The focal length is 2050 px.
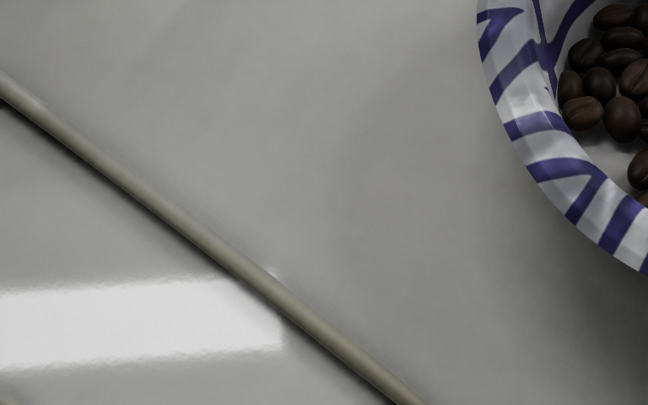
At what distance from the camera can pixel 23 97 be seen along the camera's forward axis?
1.622ft

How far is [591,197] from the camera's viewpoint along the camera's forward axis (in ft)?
1.459

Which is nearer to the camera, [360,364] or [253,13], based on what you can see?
[360,364]

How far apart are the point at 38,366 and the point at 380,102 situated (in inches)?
4.39

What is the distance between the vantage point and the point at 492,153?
0.501m

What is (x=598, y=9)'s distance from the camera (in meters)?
0.518

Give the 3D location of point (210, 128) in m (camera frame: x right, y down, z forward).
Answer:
(-0.028, -0.018, 0.500)

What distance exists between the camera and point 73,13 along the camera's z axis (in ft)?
1.702

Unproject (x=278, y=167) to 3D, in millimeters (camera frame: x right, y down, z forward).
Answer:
(-11, -8, 494)

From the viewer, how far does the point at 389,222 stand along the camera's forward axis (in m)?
0.487

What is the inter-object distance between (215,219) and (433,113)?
63mm

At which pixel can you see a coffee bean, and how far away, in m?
(611,13), 0.517 m

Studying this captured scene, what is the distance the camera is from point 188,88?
0.507 m

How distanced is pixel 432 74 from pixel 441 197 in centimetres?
3.8

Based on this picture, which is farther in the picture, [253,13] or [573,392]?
[253,13]

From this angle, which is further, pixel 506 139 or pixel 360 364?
pixel 506 139

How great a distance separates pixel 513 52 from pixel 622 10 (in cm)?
6.3

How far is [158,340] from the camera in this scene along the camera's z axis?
463 millimetres
